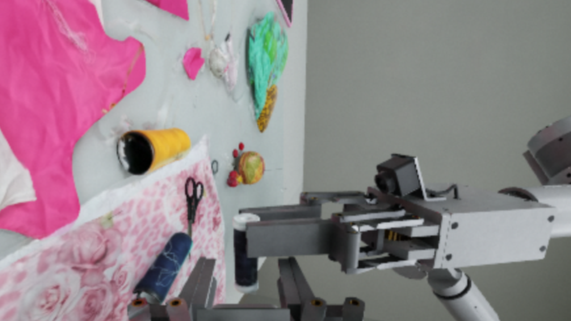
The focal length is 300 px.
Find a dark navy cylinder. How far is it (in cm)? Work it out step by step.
Pixel: (180, 247)
Edges: (153, 261), (178, 274)
Size in the image = √((178 − 153)² + (274 − 261)²) = 28 px
Physical size ≈ 3.7 cm
Distance = focal length × physical size ÷ size in the image = 300 × 3.7 ÷ 28 = 39.6 cm
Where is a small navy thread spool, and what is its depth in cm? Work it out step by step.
Pixel: (243, 272)
Edges: (246, 213), (246, 293)
Size in the image = 293 − 213 = 80 px
Physical size ≈ 6.0 cm
Distance = focal length × physical size ÷ size in the image = 300 × 6.0 ÷ 80 = 22.5 cm
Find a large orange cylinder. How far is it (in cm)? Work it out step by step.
Pixel: (137, 161)
Edges: (117, 154), (190, 149)
Size in the image = √((190 − 117)² + (154 − 149)²) = 73 px
Physical size ≈ 9.0 cm
Distance = focal length × physical size ÷ size in the image = 300 × 9.0 ÷ 73 = 37.0 cm
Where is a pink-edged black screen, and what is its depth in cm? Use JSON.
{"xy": [285, 8], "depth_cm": 83.5}
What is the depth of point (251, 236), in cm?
20.0
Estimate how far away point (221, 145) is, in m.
0.569
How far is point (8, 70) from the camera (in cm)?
22.0
